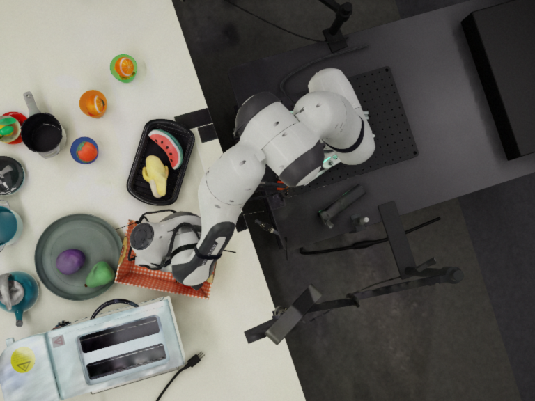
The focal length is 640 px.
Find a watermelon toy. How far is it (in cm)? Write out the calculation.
Pixel: (170, 140)
Edges: (156, 129), (181, 163)
Apparent size = sqrt((181 - 156)**2 + (163 - 129)**2) = 42 px
True size ~ 12.5 cm
Depth = focal length * true size / apparent size = 640 * 12.5 / 42 = 190.5 cm
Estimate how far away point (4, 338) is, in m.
1.83
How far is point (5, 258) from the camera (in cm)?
185.4
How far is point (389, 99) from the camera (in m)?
2.05
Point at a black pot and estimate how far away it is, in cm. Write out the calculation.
Pixel: (35, 129)
Edges: (23, 141), (50, 114)
Apparent size = sqrt((50 - 23)**2 + (141 - 114)**2) = 38 px
True size ~ 10.8 cm
Depth = focal length * true size / apparent size = 640 * 10.8 / 38 = 181.9 cm
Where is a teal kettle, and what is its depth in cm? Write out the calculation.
Pixel: (26, 301)
Edges: (19, 270), (19, 326)
Apparent size = 326 - 270 = 56 px
True size ~ 15.6 cm
Depth = focal length * true size / apparent size = 640 * 15.6 / 56 = 178.3 cm
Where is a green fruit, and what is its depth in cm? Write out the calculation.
Pixel: (102, 273)
Edges: (89, 286), (109, 266)
Apparent size = sqrt((109 - 89)**2 + (286 - 266)**2) = 28 px
True size ~ 8.1 cm
Depth = focal length * true size / apparent size = 640 * 8.1 / 28 = 185.1 cm
